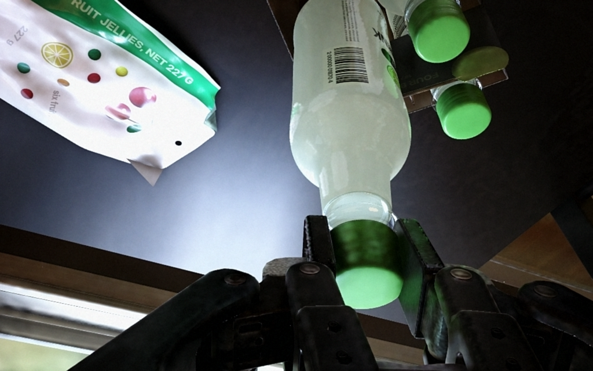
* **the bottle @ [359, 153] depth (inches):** 7
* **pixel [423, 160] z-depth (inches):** 21
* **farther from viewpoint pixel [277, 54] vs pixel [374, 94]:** pixel [277, 54]
